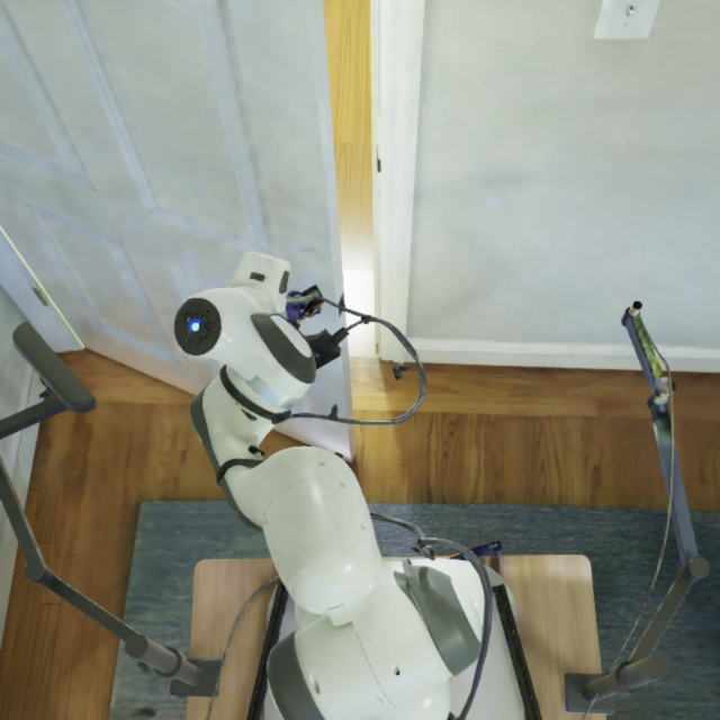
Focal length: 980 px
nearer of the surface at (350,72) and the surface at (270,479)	The surface at (270,479)
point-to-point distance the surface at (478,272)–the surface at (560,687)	3.1ft
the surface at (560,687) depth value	5.3ft
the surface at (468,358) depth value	8.6ft
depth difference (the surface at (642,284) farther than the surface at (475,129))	1.6ft
